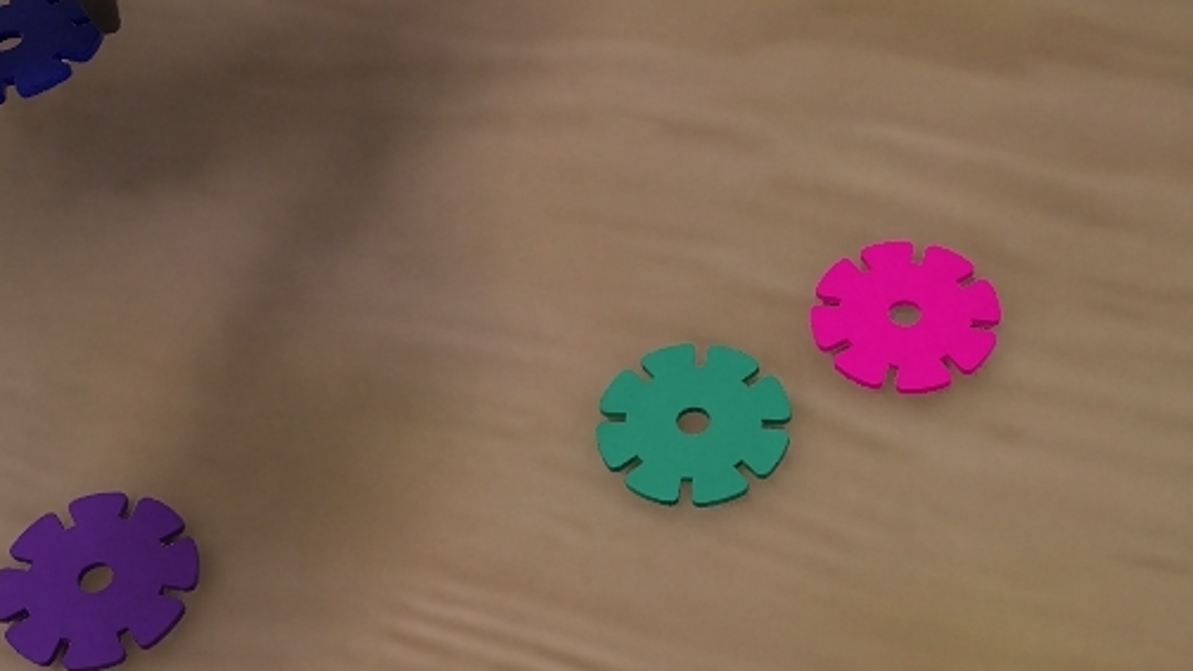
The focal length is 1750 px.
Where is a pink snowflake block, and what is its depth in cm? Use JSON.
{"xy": [871, 299], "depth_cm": 30.7}
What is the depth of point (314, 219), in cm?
32.7
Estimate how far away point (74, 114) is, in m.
0.346
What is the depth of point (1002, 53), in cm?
34.2
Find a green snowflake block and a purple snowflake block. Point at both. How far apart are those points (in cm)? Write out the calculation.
Green snowflake block: pixel (688, 454), depth ≈ 29.1 cm
Purple snowflake block: pixel (65, 615), depth ≈ 28.0 cm
Offset in the image plane ≈ 10.3 cm
Depth offset = 29.1 − 28.0 = 1.1 cm
Distance = √(offset in the image plane² + depth offset²) = √(10.3² + 1.1²) = 10.4 cm
